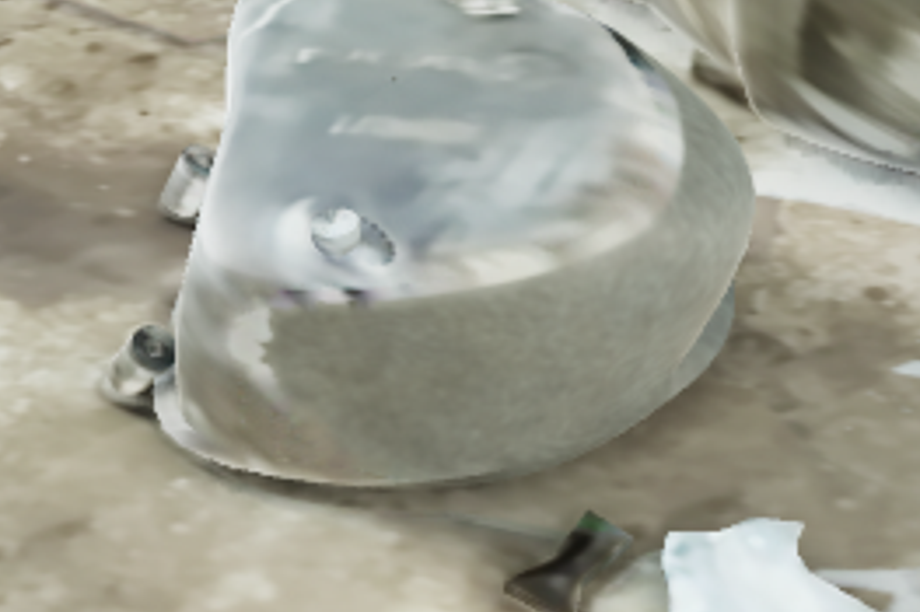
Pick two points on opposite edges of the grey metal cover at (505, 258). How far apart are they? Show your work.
Real size ≈ 17.9 cm
Endpoints: (179, 158), (730, 327)
Size in the image = √((730 − 179)² + (327 − 158)²) = 576 px
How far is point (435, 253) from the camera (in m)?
0.72
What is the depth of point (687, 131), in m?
0.77
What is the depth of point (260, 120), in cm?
75.1
